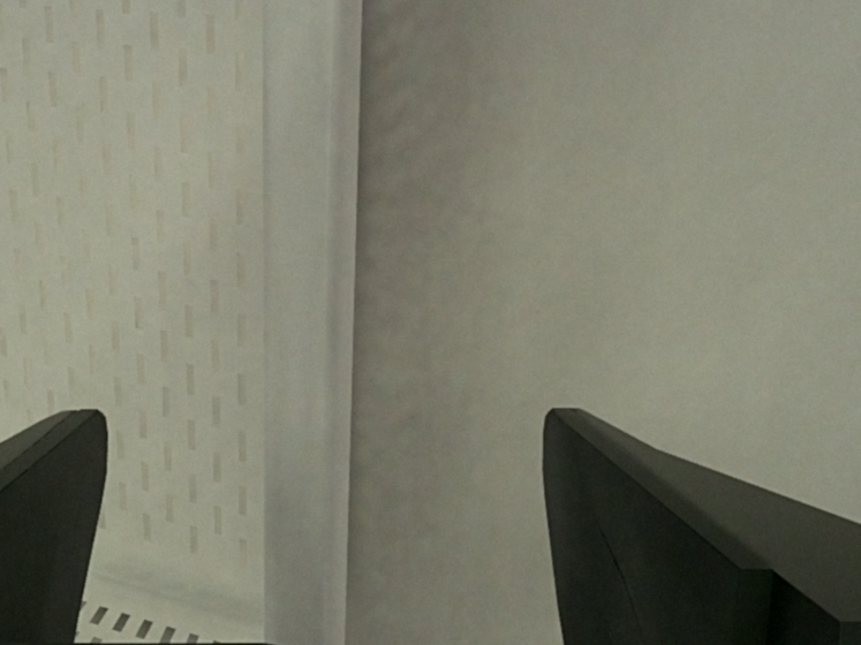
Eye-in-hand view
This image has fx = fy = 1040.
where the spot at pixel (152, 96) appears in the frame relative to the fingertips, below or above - Above.
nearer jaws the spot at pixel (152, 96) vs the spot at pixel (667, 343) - The spot at pixel (667, 343).
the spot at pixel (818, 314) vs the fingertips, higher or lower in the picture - Higher.
